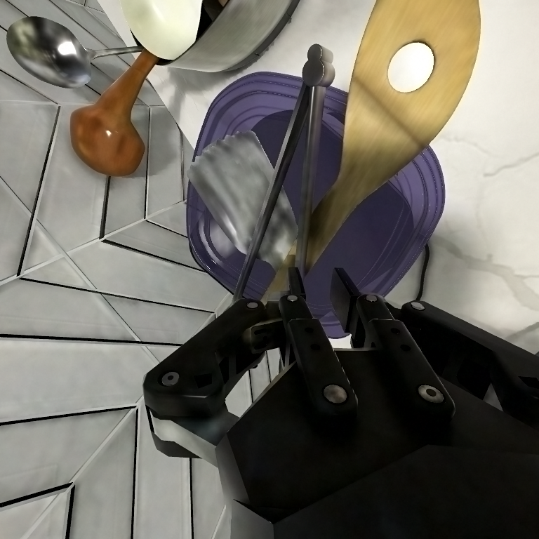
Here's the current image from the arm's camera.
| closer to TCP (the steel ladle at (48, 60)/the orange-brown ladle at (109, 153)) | orange-brown ladle |
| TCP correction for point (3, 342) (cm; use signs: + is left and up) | (+22.1, -5.5) |
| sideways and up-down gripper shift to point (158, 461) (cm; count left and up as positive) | (+13.0, -19.0) |
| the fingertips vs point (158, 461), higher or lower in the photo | higher |
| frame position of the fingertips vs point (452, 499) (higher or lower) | higher |
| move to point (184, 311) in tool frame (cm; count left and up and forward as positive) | (+12.9, -11.1, +14.1) |
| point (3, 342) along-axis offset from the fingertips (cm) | 1.5 |
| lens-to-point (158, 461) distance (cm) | 25.8 |
